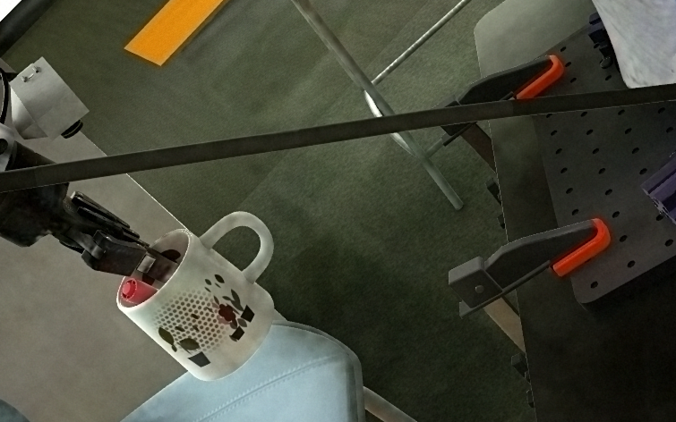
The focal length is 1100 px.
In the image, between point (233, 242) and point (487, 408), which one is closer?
point (487, 408)

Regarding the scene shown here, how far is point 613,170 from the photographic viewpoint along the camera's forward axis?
2.398 feet

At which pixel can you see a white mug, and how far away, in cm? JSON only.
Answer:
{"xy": [232, 310], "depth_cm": 92.2}

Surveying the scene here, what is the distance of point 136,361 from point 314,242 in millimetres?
636

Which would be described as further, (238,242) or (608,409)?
(238,242)

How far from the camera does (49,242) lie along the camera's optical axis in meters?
1.965

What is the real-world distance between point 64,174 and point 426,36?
7.998 ft

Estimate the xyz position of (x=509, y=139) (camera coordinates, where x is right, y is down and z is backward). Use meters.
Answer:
(0.135, -0.056, -0.861)

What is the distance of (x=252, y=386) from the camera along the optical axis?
44.52 inches

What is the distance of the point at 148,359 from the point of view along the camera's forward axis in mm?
2098

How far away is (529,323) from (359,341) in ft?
4.983

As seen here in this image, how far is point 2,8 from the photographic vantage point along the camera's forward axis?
156.8 centimetres

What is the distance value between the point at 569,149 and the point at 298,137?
0.586 meters

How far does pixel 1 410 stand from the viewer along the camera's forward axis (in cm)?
124.2

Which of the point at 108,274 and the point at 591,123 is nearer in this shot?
the point at 591,123

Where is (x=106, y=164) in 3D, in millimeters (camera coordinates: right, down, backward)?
(-44, -9, -211)

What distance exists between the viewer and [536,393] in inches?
25.70

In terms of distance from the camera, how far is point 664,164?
2.156 ft
